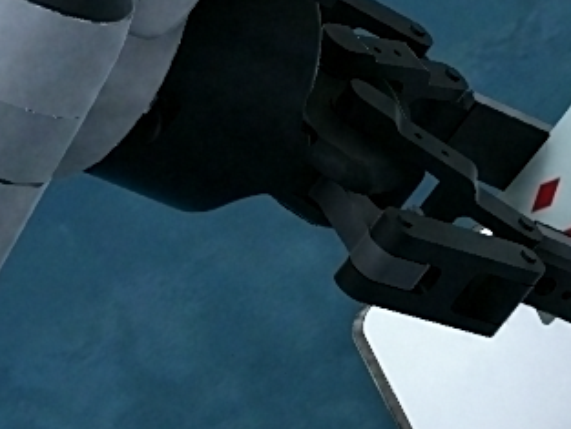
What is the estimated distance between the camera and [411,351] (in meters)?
1.768

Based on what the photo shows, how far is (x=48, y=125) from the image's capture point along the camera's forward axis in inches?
55.28

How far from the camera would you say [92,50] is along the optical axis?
140.1 cm

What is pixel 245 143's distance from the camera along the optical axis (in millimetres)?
1541

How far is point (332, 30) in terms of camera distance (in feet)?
5.227

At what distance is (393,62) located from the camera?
1.608m

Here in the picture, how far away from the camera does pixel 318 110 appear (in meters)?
1.566

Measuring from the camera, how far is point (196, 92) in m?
1.527

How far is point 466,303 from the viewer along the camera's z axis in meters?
1.574
